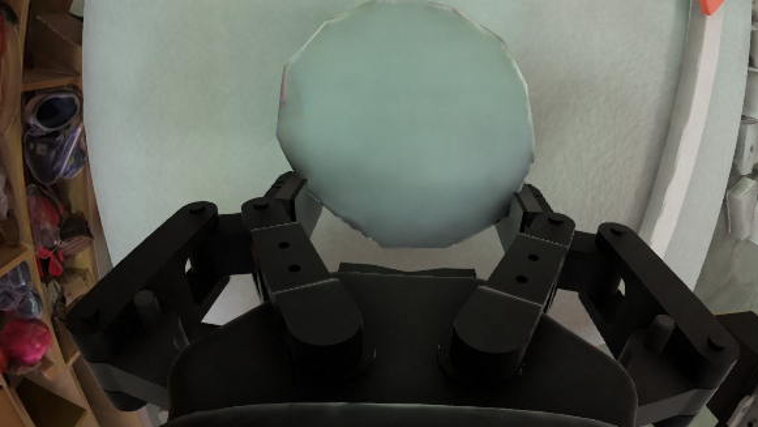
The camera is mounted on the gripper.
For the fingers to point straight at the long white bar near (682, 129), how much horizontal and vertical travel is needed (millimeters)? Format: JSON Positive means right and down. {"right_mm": 192, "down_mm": 0}
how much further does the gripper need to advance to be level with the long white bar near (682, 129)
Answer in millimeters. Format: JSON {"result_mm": 90}
